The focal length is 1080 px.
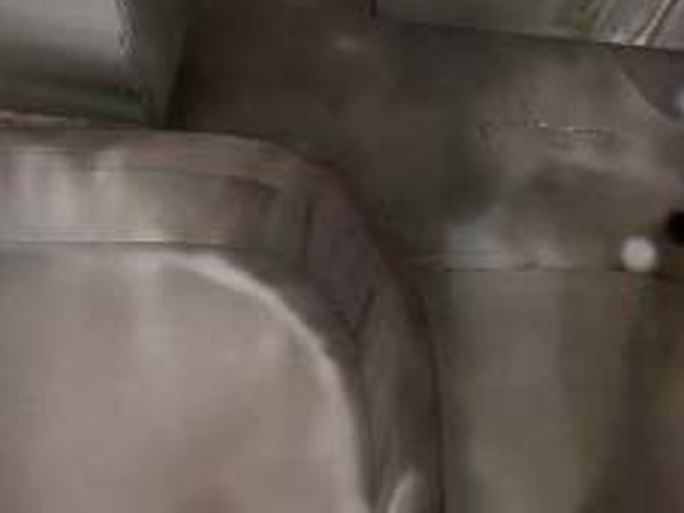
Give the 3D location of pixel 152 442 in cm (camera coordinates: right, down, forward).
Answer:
(-3.7, 3.6, 21.3)

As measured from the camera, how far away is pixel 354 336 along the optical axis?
22.1cm

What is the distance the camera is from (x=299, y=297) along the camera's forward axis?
0.742ft

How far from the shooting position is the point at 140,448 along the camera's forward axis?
21.2 cm

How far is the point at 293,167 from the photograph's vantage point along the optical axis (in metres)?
0.21

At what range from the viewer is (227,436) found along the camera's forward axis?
8.38 inches

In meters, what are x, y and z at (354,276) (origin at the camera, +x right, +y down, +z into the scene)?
(0.003, 0.004, 0.211)

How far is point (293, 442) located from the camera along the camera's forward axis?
8.34 inches

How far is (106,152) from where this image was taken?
0.21 metres

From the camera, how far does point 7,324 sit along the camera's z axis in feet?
0.74

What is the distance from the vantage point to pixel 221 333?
8.78 inches
